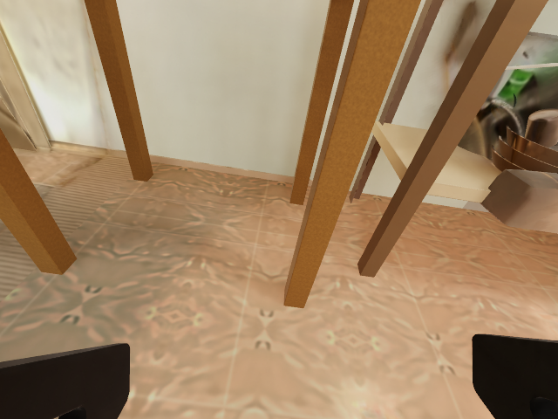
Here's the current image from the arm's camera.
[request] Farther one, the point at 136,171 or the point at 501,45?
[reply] point at 136,171
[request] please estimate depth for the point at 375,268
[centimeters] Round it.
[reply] 61
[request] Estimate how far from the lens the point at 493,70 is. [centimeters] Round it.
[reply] 34
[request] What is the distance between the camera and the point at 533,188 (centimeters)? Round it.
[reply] 40
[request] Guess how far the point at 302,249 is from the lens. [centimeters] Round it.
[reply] 42
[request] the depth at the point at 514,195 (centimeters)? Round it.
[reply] 43
